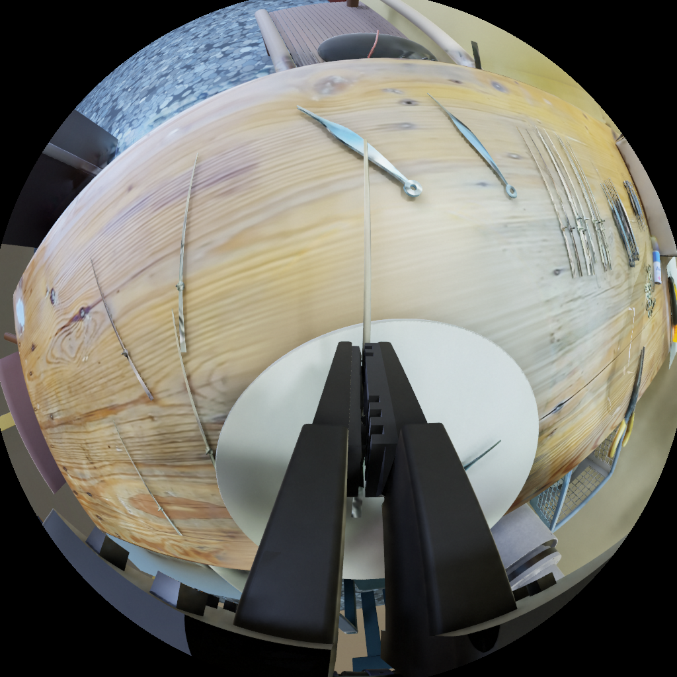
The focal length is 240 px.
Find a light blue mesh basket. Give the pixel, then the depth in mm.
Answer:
(534, 502), 486 mm

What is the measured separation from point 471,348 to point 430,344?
0.070 ft

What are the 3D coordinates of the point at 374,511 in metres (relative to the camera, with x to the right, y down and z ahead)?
(0.021, 0.098, 0.112)

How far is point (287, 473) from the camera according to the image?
2.3cm

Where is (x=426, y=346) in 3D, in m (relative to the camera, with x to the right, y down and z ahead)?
(0.038, 0.004, 0.100)

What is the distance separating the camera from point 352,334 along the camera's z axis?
100 mm

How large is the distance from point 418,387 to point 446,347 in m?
0.022

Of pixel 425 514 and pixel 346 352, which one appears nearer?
pixel 425 514

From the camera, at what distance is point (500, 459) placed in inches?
4.29

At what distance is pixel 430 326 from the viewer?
99 millimetres

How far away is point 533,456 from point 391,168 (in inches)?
7.92

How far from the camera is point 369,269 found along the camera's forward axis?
0.061 metres

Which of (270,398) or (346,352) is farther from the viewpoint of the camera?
(270,398)

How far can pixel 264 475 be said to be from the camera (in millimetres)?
109

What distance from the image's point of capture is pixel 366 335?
65 millimetres

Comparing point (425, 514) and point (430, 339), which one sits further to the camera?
point (430, 339)

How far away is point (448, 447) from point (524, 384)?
0.390 feet

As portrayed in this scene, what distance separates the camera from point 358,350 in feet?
0.205
